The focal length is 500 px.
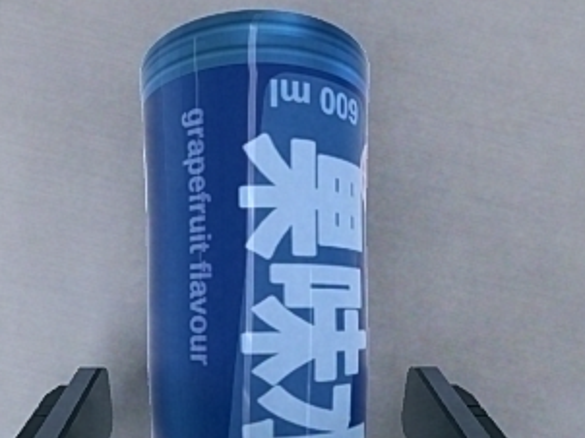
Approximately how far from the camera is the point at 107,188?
182 millimetres

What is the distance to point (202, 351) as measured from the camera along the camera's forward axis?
0.114 meters

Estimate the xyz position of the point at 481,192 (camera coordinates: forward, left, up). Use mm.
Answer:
(195, -68, 8)

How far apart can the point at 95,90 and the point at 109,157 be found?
0.026m

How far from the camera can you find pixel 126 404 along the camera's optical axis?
0.536ft

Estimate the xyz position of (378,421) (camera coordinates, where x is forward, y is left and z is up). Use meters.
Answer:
(0.171, -0.031, -0.072)

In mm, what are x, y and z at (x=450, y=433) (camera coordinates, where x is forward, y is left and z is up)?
(109, -36, -49)

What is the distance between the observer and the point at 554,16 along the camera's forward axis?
21.5 centimetres

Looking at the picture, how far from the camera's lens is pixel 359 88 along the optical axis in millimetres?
142

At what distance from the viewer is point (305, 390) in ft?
0.371

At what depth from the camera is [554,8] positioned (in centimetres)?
21.5

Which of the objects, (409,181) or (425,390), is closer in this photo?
(425,390)

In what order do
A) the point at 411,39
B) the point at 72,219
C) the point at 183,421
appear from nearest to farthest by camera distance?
the point at 183,421
the point at 72,219
the point at 411,39

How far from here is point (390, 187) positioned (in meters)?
0.192

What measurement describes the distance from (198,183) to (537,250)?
5.23 inches

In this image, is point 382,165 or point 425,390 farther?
point 382,165

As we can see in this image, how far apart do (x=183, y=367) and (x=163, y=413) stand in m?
0.015

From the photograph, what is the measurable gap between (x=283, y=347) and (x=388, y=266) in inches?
3.21

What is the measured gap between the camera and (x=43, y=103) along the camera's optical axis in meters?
0.188

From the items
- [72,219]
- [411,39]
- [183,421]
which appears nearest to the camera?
[183,421]

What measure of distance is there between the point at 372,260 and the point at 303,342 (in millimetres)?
76

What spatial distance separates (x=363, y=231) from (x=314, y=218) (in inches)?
0.83
